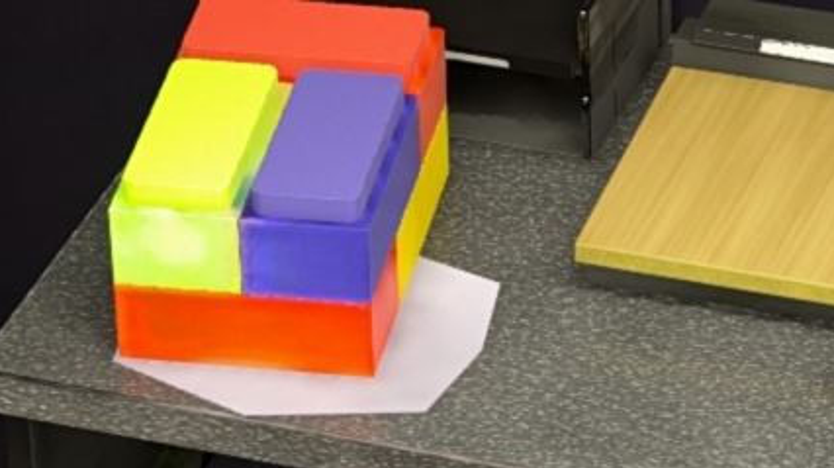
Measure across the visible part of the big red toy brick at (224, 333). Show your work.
True size ~ 20.9 cm
Edge pixels: (119, 351), (398, 305)
Size in the image = sqrt((398 - 119)**2 + (351 - 305)**2) = 283 px
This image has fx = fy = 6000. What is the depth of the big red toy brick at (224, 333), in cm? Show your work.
Distance from the camera = focal length * true size / size in the image = 6000 * 20.9 / 283 = 443.1 cm
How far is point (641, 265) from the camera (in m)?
4.454
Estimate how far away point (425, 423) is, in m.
4.363
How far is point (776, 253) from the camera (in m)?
4.449
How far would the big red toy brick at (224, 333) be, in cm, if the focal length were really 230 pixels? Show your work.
Distance from the camera = focal length * true size / size in the image = 230 * 20.9 / 283 = 17.0 cm
